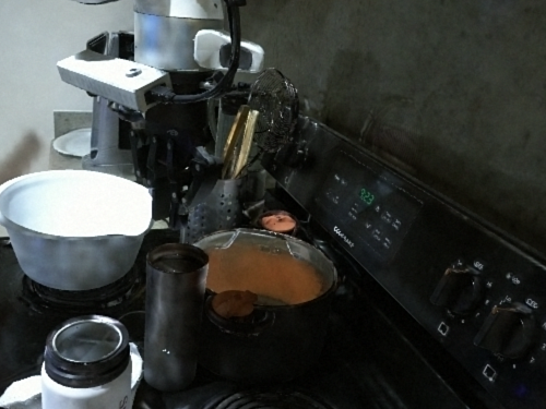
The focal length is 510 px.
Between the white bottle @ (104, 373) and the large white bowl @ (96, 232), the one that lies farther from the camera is the large white bowl.
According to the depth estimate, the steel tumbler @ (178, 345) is 650 millimeters from the camera.
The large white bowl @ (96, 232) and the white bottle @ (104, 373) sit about 644 millimeters from each other.
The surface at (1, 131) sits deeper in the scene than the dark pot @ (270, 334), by 1025 millimeters.
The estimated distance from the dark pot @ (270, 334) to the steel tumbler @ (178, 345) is 120 millimeters.
